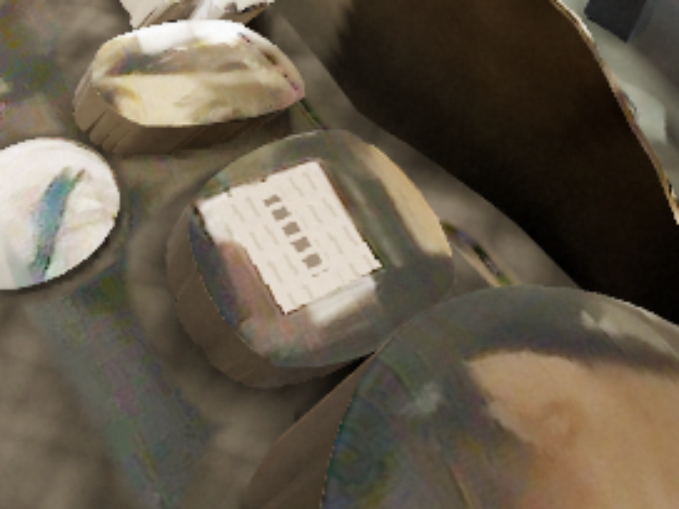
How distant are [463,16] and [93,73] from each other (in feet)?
0.621

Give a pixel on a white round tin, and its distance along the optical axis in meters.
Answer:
(71, 193), 0.345 meters

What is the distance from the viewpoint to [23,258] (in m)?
0.321

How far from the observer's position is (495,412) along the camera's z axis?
219 millimetres

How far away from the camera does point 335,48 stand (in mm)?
489

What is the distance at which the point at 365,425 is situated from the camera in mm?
218

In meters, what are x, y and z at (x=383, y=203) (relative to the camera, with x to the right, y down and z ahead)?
(0.020, -0.024, 0.332)

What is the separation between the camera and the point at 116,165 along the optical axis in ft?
1.227

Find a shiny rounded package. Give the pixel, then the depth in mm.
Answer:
(195, 71), 359 mm

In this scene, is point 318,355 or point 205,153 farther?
point 205,153

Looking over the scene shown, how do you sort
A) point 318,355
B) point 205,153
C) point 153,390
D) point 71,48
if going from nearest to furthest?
point 318,355 < point 153,390 < point 205,153 < point 71,48

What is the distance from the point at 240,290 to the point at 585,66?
16.9cm

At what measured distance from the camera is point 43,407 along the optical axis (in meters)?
0.292

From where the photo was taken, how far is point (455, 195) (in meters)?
0.391

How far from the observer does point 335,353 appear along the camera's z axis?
0.284 metres

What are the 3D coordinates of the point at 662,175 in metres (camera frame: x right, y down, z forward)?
(0.130, -0.035, 0.271)

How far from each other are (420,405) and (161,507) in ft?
0.407

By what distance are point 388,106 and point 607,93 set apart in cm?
22.2

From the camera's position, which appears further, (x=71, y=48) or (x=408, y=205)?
(x=71, y=48)
